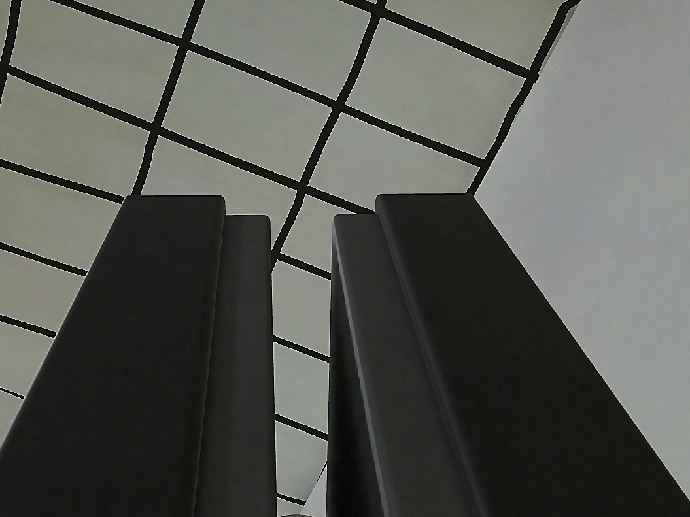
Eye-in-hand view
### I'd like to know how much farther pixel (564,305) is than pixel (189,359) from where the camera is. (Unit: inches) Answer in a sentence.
I'd say 13.0 in.

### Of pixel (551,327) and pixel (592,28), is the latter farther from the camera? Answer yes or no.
Yes.

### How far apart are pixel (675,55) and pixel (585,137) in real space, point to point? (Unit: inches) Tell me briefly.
Around 2.3 in, point to point.

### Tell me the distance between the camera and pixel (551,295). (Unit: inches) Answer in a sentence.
Its depth is about 15.2 in.

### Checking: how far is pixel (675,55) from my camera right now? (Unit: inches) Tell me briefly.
Around 14.1 in.

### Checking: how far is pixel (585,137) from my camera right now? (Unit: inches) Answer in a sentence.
The depth is 16.0 in.

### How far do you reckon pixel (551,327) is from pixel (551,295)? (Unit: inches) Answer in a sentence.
The distance is about 13.7 in.

